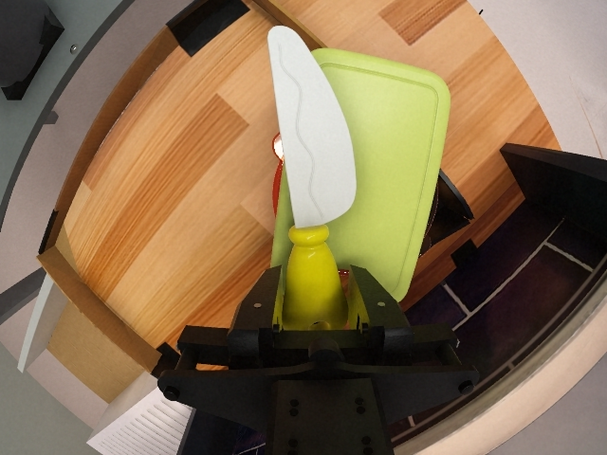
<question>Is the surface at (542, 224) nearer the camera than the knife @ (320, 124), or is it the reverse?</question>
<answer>Looks like the knife @ (320, 124).</answer>
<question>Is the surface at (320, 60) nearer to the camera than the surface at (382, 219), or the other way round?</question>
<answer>Looks like the surface at (320, 60).</answer>
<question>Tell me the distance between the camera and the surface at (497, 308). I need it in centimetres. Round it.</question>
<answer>15 cm.</answer>
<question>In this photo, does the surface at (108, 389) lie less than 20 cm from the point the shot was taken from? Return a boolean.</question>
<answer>false</answer>
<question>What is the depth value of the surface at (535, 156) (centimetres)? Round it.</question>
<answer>14 cm from the camera.</answer>
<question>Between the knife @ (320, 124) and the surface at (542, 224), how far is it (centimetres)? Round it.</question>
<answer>They're about 18 cm apart.</answer>
